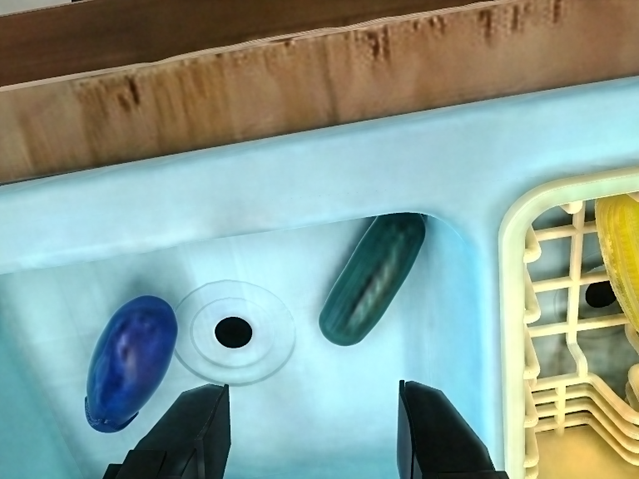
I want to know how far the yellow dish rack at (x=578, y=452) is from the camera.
0.289 meters.
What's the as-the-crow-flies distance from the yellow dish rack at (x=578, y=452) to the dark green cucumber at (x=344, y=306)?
0.137 meters.
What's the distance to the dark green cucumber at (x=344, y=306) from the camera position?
0.257 meters.
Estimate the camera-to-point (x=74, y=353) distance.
0.291 meters.
